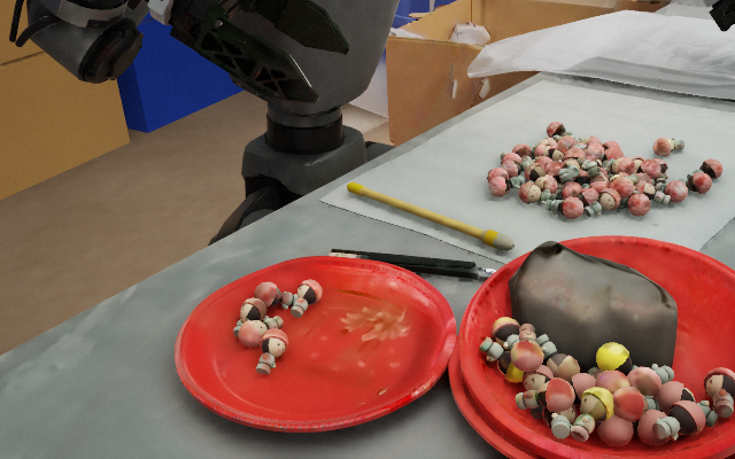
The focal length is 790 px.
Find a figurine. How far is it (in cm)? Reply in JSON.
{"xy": [633, 402], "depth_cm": 42.0}
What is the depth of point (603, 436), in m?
0.427
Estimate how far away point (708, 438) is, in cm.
40.9
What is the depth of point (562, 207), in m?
0.676
